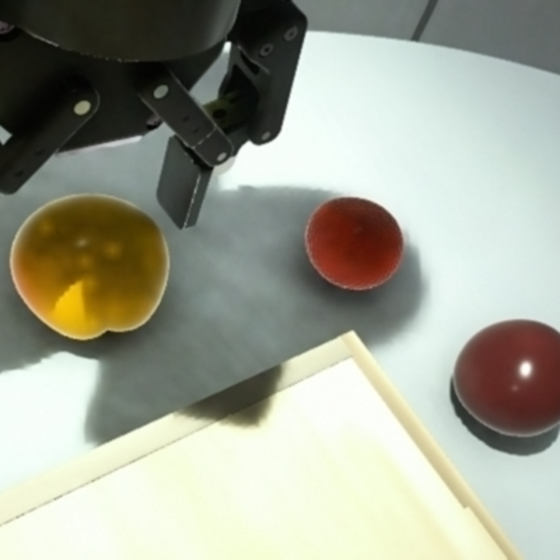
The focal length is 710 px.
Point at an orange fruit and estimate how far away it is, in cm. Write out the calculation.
Position in the image: (59, 259)
Opposite edges: (14, 281), (167, 248)
Size in pixels = √((167 − 14)² + (281 − 248)²) = 157 px
Physical size ≈ 5.8 cm
Depth = focal length × physical size ÷ size in pixels = 710 × 5.8 ÷ 157 = 26.2 cm
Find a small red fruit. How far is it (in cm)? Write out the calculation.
Position in the image: (353, 241)
Opposite edges: (305, 244), (402, 244)
Size in pixels = 402 − 305 = 97 px
Physical size ≈ 4.6 cm
Depth = focal length × physical size ÷ size in pixels = 710 × 4.6 ÷ 97 = 33.7 cm
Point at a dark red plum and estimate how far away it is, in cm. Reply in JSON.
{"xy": [504, 361], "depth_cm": 29.1}
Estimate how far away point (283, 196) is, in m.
0.374
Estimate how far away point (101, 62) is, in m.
0.201
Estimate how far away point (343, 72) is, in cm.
46.0
